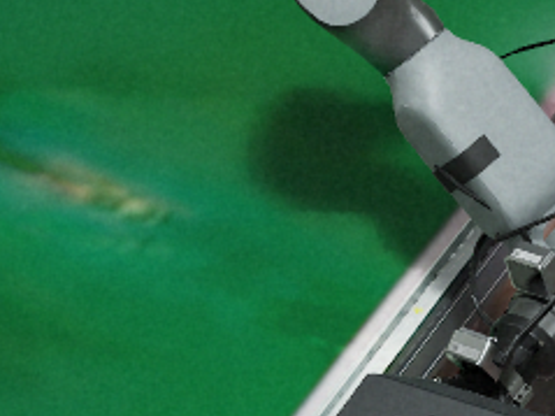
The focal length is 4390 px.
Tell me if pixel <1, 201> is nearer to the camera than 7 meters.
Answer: yes
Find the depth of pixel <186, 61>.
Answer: roughly 4.3 meters
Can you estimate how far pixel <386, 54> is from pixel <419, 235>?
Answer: roughly 0.3 meters
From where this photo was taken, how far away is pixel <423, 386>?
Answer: roughly 3.6 meters
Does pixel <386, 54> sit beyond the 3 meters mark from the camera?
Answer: yes
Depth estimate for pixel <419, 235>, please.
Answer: roughly 4.1 meters
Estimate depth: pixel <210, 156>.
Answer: roughly 4.2 meters
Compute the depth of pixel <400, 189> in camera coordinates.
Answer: roughly 4.1 meters
